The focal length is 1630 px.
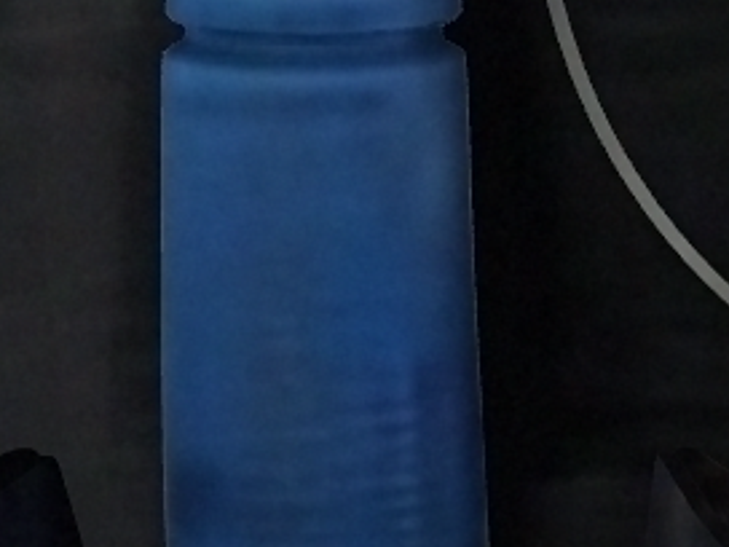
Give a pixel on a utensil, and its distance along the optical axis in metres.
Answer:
[322,148], 0.099 metres

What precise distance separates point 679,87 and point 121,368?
46 mm

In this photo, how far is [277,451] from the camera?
0.342 feet

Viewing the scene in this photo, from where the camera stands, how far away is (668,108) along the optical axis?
114 millimetres

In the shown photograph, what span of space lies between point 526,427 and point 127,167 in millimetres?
35

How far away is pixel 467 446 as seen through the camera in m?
0.106

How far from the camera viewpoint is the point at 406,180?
0.100 metres

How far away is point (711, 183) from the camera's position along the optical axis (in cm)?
11.5

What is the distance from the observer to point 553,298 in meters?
0.119

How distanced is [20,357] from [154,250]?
1.3cm

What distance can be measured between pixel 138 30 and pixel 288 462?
3.3cm

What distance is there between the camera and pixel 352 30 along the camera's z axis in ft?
0.324

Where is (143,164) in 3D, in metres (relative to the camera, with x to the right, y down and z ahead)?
(-0.016, -0.008, 0.118)

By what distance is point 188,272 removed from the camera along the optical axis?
103mm

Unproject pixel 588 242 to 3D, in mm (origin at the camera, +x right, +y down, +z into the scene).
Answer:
(16, -2, 117)
